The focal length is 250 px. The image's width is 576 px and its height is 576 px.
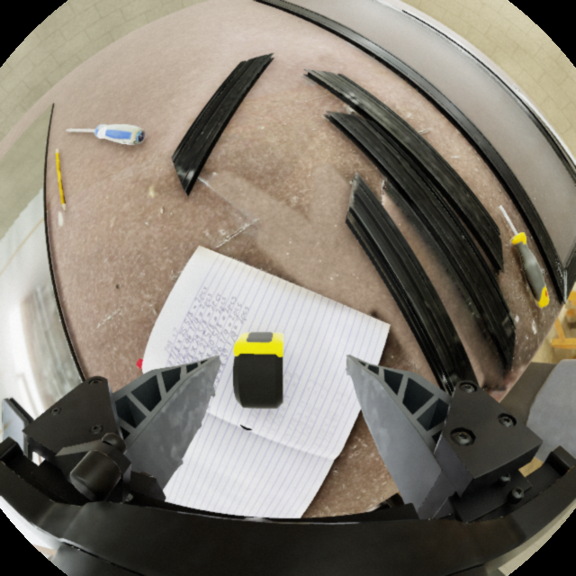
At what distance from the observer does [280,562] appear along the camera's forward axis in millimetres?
10

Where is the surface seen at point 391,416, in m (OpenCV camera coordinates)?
(0.031, 0.038, 0.063)

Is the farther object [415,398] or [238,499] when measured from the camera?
[238,499]

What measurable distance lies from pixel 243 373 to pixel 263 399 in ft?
0.078

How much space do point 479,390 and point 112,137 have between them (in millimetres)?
448

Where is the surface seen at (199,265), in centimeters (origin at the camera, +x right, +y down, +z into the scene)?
(-8.7, -2.2, 23.5)

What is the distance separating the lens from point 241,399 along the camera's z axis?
0.546ft

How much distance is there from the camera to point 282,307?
0.230m

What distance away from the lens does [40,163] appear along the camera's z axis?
0.275 m

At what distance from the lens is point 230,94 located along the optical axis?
272 mm

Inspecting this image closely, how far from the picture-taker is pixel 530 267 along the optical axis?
22.9 cm

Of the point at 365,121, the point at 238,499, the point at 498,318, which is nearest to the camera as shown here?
the point at 238,499

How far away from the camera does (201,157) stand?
0.835 feet

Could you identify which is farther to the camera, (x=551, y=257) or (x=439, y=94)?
(x=439, y=94)

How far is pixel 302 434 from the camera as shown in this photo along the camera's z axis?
204mm

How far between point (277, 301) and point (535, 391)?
40.7 centimetres

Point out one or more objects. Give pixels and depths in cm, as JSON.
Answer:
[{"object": "black profile", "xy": [423, 319], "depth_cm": 22.7}, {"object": "long dark profile", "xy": [464, 197], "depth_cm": 25.0}, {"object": "blue grey screwdriver", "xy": [118, 131], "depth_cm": 24.9}, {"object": "black yellow tape measure", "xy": [259, 373], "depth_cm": 16.6}, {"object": "yellow grey screwdriver", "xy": [530, 274], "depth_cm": 23.0}]

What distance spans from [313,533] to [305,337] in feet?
0.698
